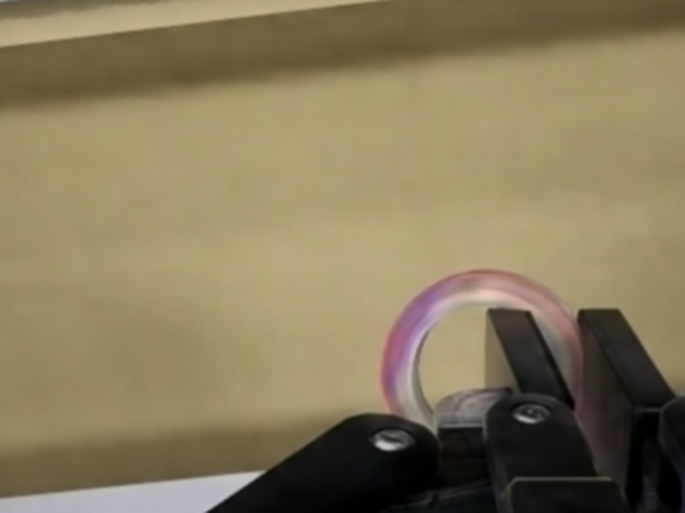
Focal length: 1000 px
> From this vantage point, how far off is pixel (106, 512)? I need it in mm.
285 mm
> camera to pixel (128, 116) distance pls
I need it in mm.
368 mm
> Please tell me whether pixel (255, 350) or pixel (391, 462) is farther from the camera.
pixel (255, 350)
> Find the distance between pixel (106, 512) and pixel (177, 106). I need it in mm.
151 mm
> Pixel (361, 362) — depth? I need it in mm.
408 mm
